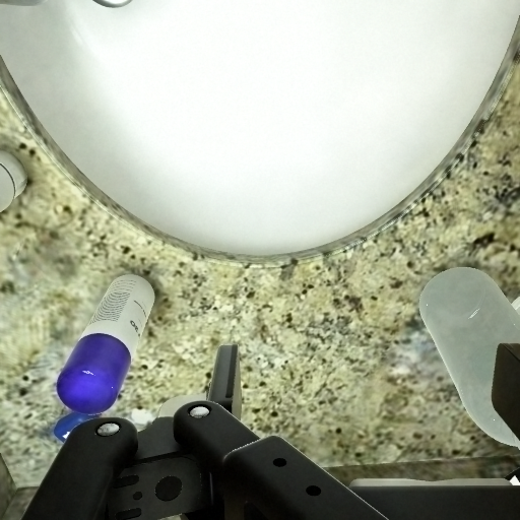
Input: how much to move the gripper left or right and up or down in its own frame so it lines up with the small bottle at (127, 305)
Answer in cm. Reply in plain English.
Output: The alignment correction needed for the small bottle at (127, 305) in the gripper frame is 12.8 cm to the left and 4.6 cm down.
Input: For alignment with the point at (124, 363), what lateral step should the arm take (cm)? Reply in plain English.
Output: The lateral offset of the point at (124, 363) from the gripper fingertips is 11.9 cm to the left.
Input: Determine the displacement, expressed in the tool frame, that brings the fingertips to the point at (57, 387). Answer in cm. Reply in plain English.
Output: Measured from the fingertips in the gripper frame, the point at (57, 387) lies 15.2 cm to the left, 7.2 cm down and 10.8 cm forward.
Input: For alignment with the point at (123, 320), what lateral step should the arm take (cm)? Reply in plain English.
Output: The lateral offset of the point at (123, 320) from the gripper fingertips is 12.6 cm to the left.
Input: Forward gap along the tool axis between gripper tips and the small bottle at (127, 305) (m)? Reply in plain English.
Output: Projected onto the approach axis, the distance from the fingertips to the small bottle at (127, 305) comes to 0.178 m.
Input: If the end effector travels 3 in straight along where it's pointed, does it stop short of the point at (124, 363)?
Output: Yes
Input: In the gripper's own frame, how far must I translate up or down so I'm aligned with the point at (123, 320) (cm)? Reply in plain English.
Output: The TCP, moving up or down in the end effector's frame to center on the point at (123, 320), needs to go 5.1 cm down.
